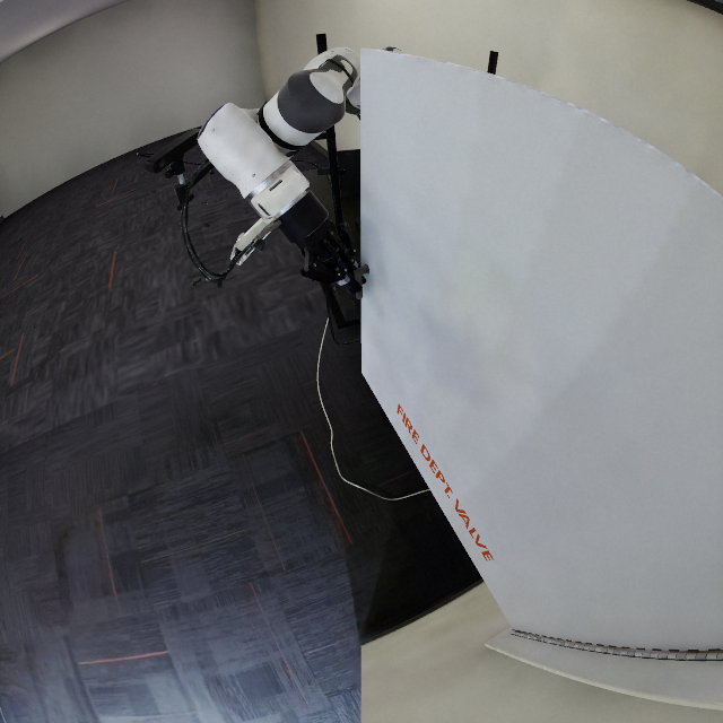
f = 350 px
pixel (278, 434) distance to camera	169 cm
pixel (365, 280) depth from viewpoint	57 cm
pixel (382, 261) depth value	48 cm
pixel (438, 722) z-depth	29 cm
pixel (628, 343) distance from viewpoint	18 cm
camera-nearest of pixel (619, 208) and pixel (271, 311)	pixel (619, 208)
